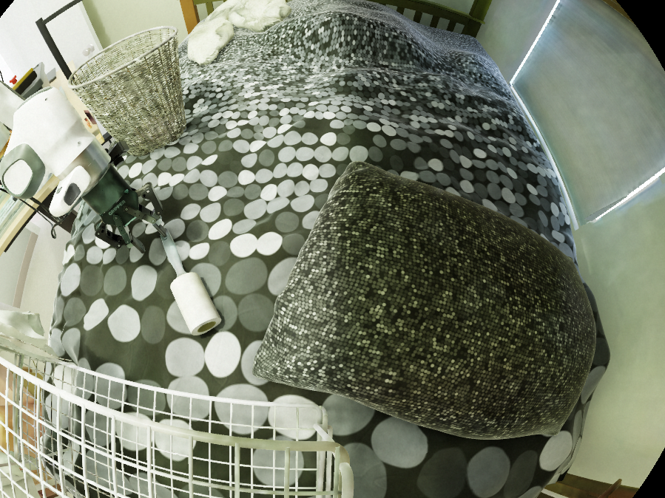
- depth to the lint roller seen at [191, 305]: 41.8 cm.
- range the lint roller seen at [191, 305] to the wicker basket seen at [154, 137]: 42.3 cm.
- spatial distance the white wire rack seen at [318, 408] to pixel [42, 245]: 225.7 cm.
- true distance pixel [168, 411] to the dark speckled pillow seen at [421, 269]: 49.9 cm.
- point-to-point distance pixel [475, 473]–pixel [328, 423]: 30.8 cm.
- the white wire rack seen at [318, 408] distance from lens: 28.5 cm.
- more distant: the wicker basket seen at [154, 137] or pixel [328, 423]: The wicker basket seen at [154, 137].
